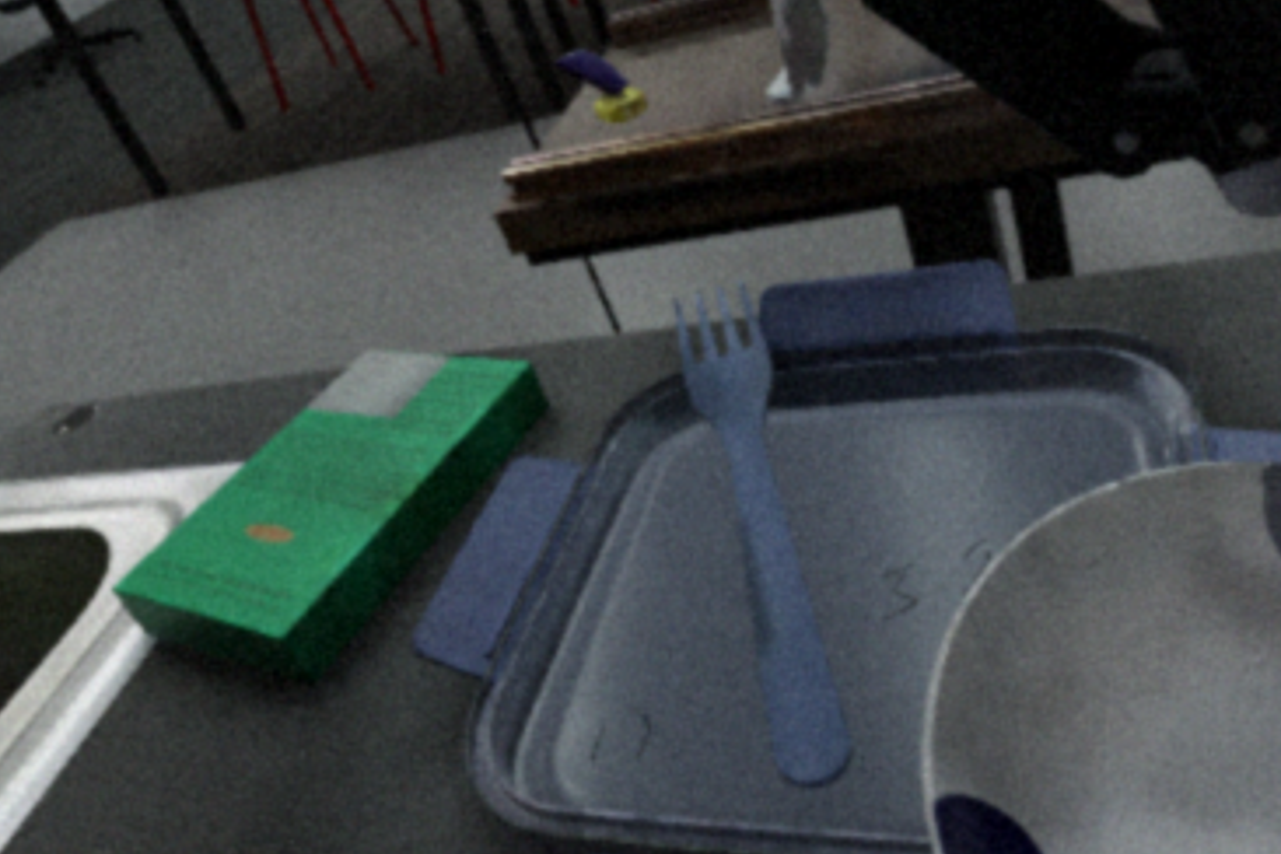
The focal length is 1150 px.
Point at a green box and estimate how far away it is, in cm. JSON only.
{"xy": [418, 467], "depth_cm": 37.1}
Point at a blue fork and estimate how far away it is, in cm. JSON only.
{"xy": [813, 705], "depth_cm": 26.1}
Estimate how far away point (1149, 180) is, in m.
2.029
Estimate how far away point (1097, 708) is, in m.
0.211
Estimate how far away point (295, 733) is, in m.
0.319
